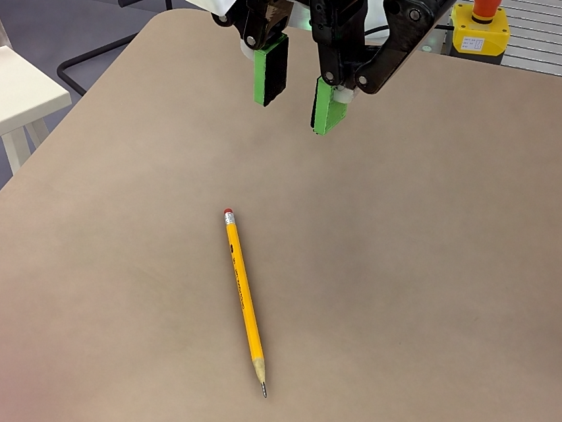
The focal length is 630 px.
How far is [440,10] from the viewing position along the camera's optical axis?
10.36 inches

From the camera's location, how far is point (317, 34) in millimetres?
295

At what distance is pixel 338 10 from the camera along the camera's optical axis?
28.9 centimetres

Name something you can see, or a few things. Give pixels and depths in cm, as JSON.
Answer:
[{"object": "yellow pencil", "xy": [230, 230], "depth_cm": 47.8}]

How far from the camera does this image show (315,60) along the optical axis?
662 mm

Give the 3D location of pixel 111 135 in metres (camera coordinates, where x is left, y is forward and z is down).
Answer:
(0.152, 0.561, -0.068)

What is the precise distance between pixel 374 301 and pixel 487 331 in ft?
0.260

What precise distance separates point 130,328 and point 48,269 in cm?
8.3

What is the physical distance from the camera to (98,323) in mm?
423

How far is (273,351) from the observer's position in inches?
16.30

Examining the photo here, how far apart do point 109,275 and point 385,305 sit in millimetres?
199

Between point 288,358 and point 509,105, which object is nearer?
point 288,358

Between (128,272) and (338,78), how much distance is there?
22.8cm

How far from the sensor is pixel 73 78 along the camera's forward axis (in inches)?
84.58

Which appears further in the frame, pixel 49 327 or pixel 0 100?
pixel 0 100

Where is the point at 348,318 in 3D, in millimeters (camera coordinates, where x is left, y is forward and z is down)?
(-46, 435, 75)

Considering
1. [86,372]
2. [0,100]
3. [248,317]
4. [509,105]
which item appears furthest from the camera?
[0,100]

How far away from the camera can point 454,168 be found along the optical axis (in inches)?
21.67
